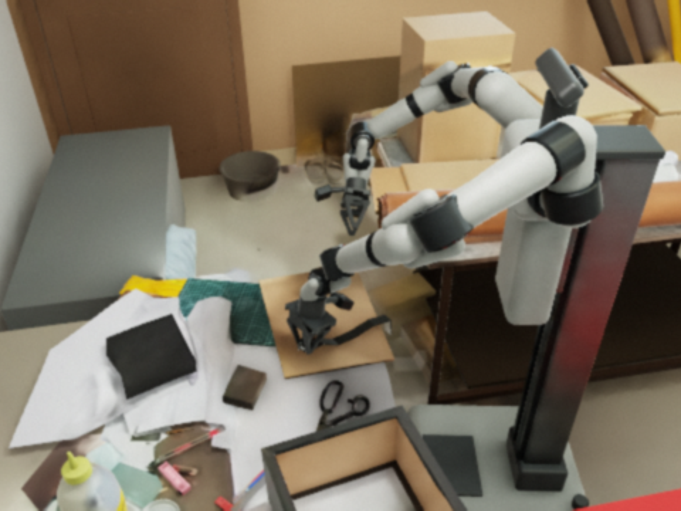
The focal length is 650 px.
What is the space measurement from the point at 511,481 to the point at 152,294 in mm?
1134

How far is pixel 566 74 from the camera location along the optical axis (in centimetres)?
111.6

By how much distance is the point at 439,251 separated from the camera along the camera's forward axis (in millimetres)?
1044

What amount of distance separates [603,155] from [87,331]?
46.02 inches

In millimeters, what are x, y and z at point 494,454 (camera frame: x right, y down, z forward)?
(444, 576, 1889)

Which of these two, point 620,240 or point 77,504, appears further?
point 620,240

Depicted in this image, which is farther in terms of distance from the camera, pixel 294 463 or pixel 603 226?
pixel 603 226

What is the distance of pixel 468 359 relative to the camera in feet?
7.288

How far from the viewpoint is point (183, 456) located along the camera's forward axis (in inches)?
49.50

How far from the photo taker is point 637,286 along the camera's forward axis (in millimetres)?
2528

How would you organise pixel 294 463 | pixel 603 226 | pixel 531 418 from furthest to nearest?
pixel 531 418 → pixel 603 226 → pixel 294 463

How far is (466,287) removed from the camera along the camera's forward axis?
2526 millimetres

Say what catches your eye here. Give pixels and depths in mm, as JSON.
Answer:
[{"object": "white paper", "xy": [214, 345], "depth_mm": 1465}, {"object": "black strip", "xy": [368, 325], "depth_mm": 1529}, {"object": "black framed box", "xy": [369, 440], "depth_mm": 1181}]

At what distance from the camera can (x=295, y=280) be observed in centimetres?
167.3

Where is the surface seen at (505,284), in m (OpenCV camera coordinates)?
(0.359, 0.063, 1.425)

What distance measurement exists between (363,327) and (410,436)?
0.441 metres

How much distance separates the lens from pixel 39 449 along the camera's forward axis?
49.97 inches

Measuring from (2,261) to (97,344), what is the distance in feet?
3.988
